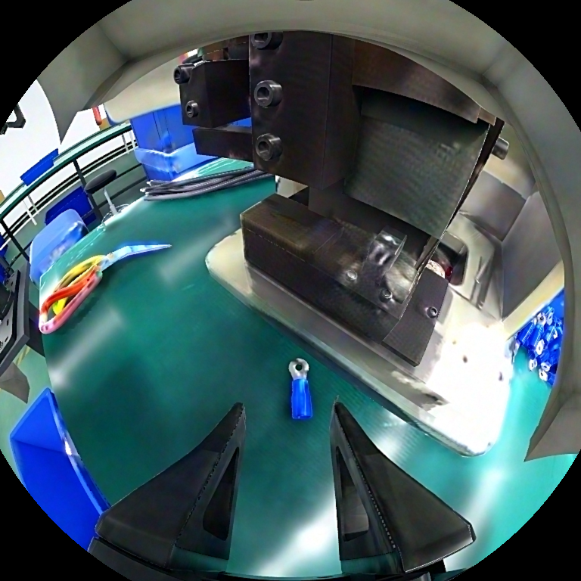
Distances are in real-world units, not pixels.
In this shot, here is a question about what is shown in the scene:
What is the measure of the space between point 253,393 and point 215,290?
0.095 metres

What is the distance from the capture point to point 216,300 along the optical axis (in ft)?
0.614

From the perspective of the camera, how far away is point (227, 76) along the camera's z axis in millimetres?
69

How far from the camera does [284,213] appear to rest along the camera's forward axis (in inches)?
5.06

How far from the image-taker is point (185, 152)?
47.17 inches

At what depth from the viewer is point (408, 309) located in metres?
0.125

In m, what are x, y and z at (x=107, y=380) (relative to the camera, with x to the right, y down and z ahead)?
(-0.152, 0.075, 0.136)

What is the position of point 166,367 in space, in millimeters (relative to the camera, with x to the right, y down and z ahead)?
(-95, 58, 149)

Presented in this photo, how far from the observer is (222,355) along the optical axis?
0.518 feet

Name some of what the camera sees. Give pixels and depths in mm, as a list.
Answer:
- dark grey cable (151, 189): 288 mm
- blue connector (302, 396): 129 mm

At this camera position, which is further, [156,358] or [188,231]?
[188,231]

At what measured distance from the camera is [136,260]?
21.9 centimetres

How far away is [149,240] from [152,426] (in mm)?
210

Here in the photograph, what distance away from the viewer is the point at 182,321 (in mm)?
174

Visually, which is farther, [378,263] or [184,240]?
[184,240]

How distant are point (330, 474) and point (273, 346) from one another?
0.099m

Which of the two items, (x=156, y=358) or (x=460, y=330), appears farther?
(x=156, y=358)

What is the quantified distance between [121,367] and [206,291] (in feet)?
0.337
